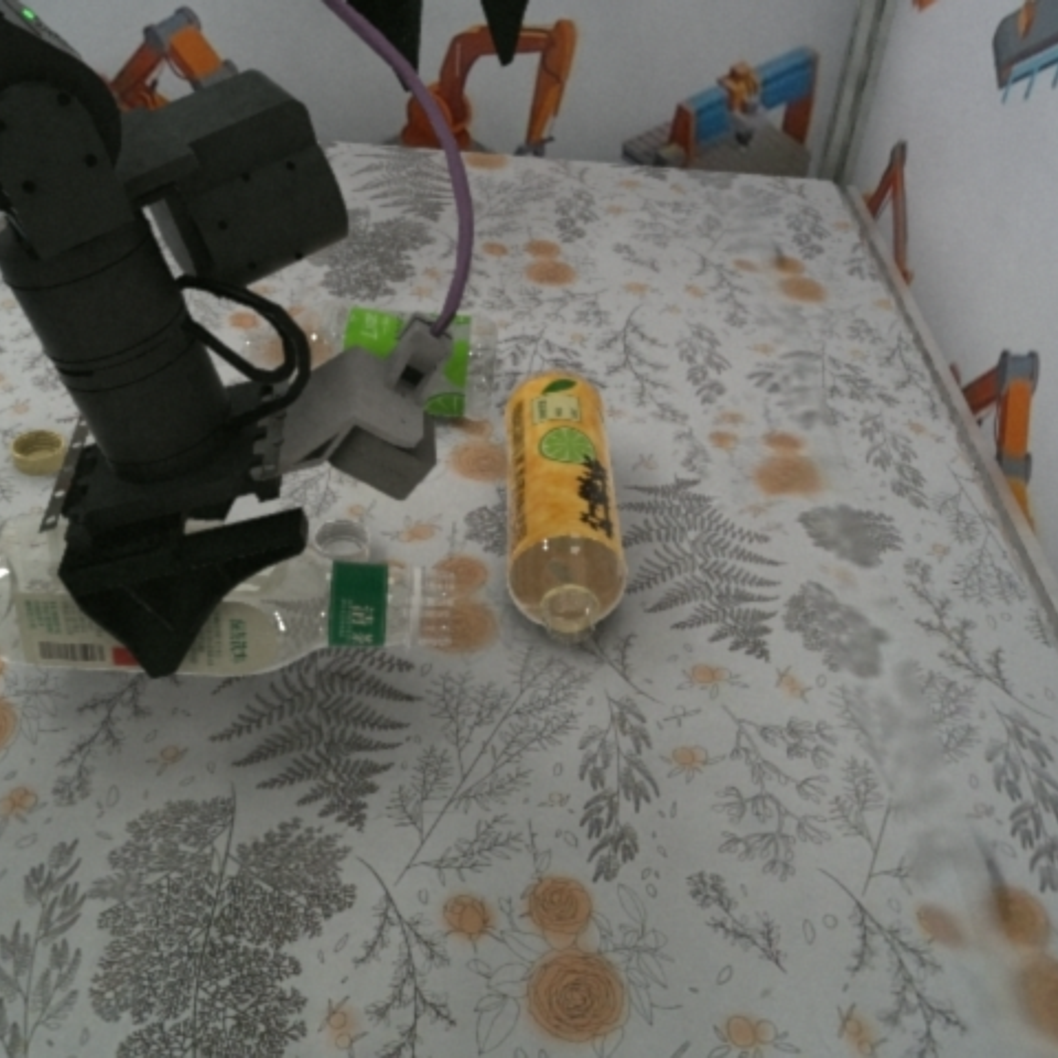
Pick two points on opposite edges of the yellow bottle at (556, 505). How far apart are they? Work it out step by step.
Physical size ≈ 6.0 cm
Endpoints: (507, 506), (617, 505)
Size in pixels = √((617 - 507)² + (506 - 505)²) = 110 px
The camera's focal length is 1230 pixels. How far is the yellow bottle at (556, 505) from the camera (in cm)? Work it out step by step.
Distance from the camera = focal length · physical size / size in pixels = 1230 · 6.0 / 110 = 67.1 cm
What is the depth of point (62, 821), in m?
0.544
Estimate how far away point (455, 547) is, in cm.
71.1
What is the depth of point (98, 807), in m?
0.551
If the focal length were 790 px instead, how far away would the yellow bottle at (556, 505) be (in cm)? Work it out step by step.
Distance from the camera = focal length · physical size / size in pixels = 790 · 6.0 / 110 = 43.1 cm
